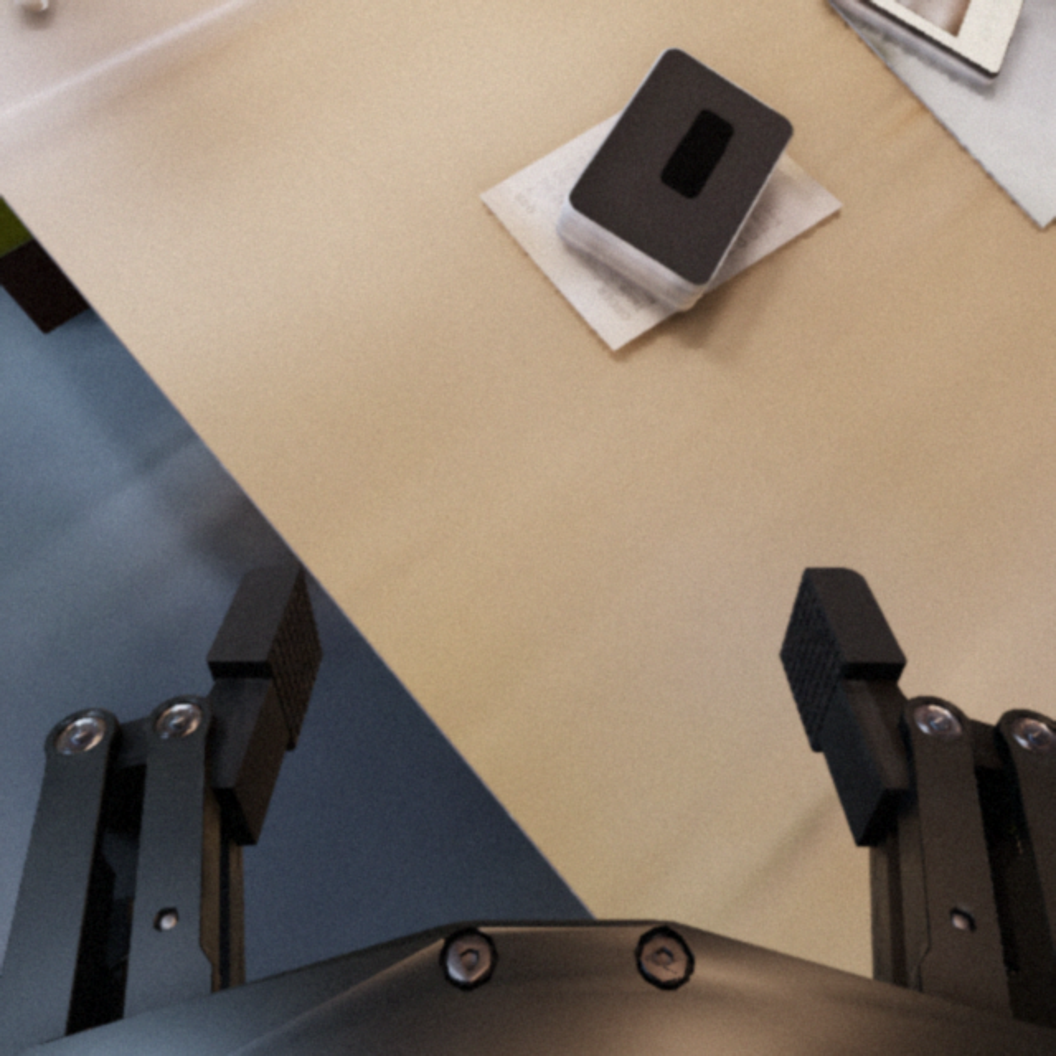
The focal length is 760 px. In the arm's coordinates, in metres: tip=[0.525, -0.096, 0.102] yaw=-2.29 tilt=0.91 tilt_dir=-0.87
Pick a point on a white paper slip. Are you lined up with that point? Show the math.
White paper slip: at (603, 301)
Where the gripper would land if lowered vertically: (457, 668)
Gap right in the image ≈ 0.049 m
Gap up in the image ≈ 0.132 m
Image right, in the arm's axes = (cos(yaw), sin(yaw)) = (cos(-2.29), sin(-2.29)) = (-0.659, -0.752)
Image up, in the arm's axes = (-sin(yaw), cos(yaw)) = (0.752, -0.659)
Move = gap right · image right + gap up · image up = 0.049 · (-0.659, -0.752) + 0.132 · (0.752, -0.659) = (0.067, -0.124) m
Target = tip + move = (0.525, -0.096) + (0.067, -0.124) = (0.592, -0.220) m
Length of the move = √(0.067² + (-0.124)²) = 0.141 m
Lined up (within 0.02 m)? 0.141 ≥ 0.02, so no
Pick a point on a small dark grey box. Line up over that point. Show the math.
Small dark grey box: at (698, 137)
Where the gripper would land if lowered vertically: (457, 668)
Gap right in the image ≈ 0.081 m
Gap up in the image ≈ 0.192 m
Image right, in the arm's axes = (cos(yaw), sin(yaw)) = (cos(-2.29), sin(-2.29)) = (-0.659, -0.752)
Image up, in the arm's axes = (-sin(yaw), cos(yaw)) = (0.752, -0.659)
Move = gap right · image right + gap up · image up = 0.081 · (-0.659, -0.752) + 0.192 · (0.752, -0.659) = (0.091, -0.187) m
Target = tip + move = (0.525, -0.096) + (0.091, -0.187) = (0.616, -0.283) m
Length of the move = √(0.091² + (-0.187)²) = 0.208 m
Lined up already (within 0.02 m)? 0.208 ≥ 0.02, so no
